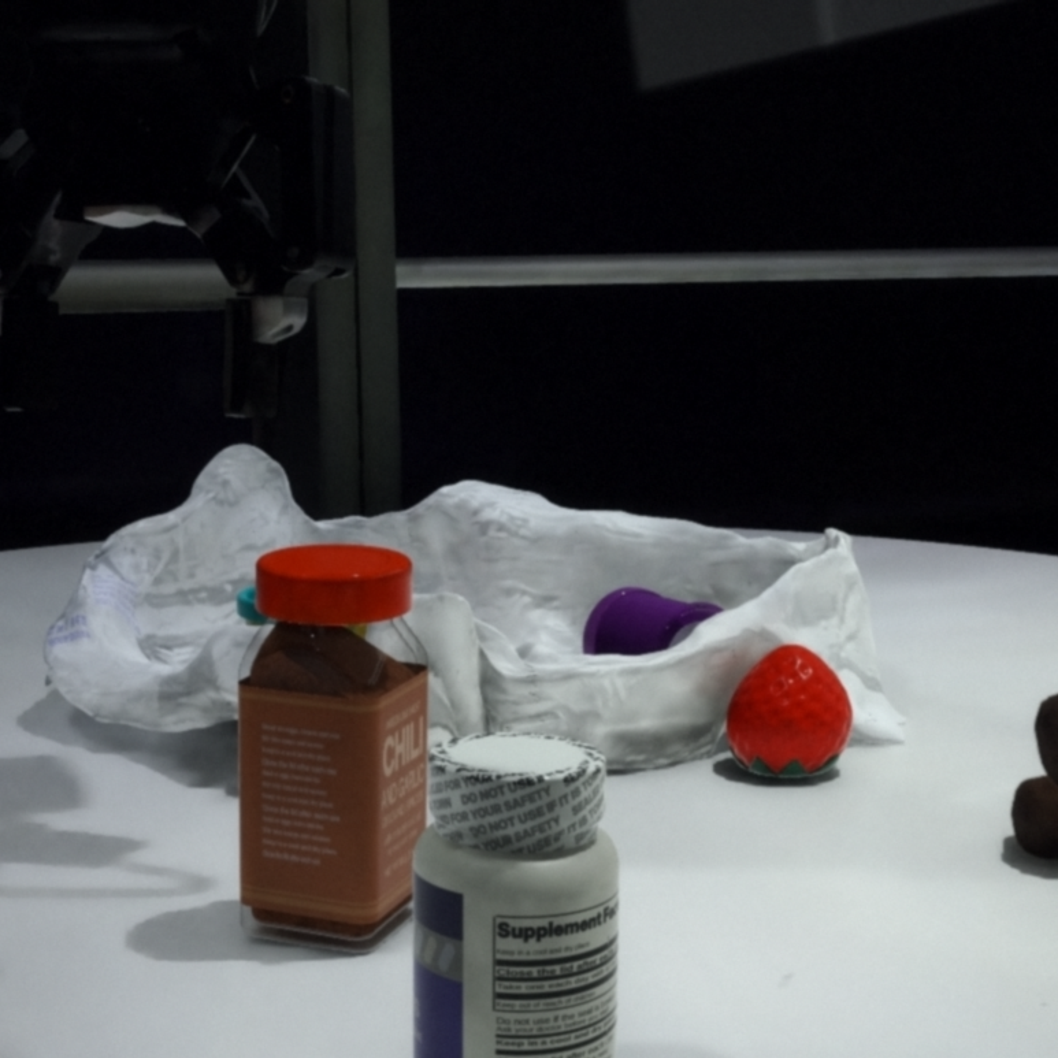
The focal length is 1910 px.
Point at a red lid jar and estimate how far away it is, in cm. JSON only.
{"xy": [318, 873], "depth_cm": 53.0}
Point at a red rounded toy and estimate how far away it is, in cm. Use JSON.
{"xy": [787, 711], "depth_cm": 68.8}
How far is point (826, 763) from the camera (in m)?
0.70
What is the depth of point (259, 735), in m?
0.53
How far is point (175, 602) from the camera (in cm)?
84.4
